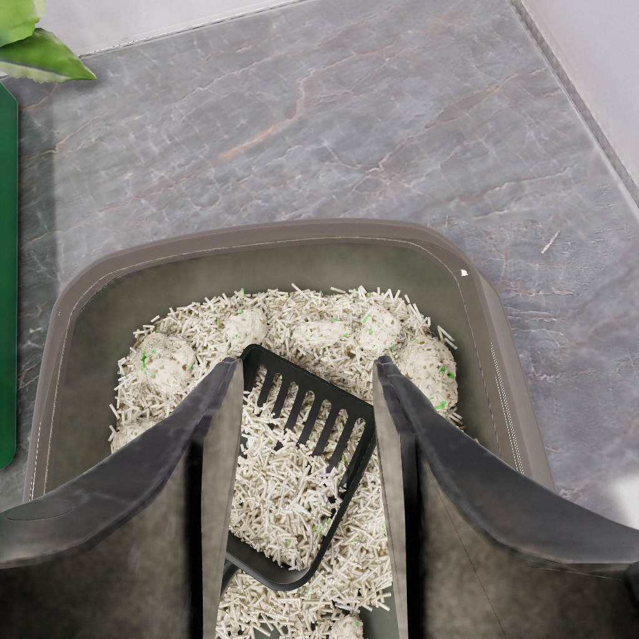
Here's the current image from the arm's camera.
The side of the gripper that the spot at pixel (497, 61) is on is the right.
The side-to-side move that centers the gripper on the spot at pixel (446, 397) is 78 mm right.
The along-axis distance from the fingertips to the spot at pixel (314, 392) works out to 76 mm.
